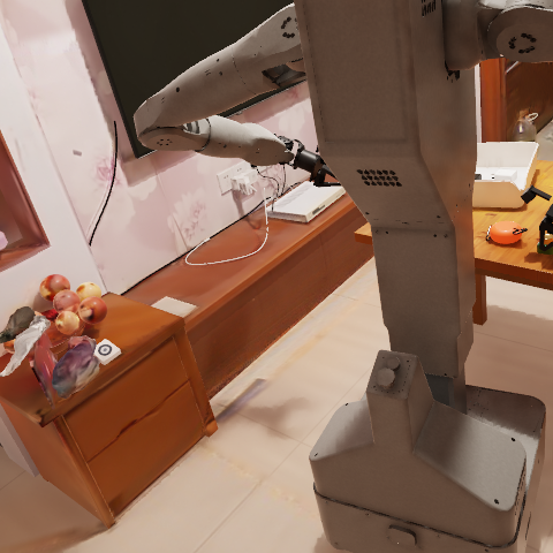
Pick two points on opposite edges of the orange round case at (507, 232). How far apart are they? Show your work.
Physical span ≈ 9.1 cm
Endpoints: (487, 232), (521, 232)
Span in pixels = 521 - 487 = 34 px
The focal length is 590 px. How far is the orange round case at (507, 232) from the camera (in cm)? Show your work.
Distance from the camera = focal length · physical span / span in pixels = 590 · 9.1 / 34 = 157.9 cm
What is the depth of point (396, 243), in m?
1.27
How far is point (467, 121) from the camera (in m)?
1.20
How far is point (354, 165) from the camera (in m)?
1.04
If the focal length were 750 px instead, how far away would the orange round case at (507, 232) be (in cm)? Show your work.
Distance from the camera = focal length · physical span / span in pixels = 750 · 9.1 / 34 = 200.7 cm
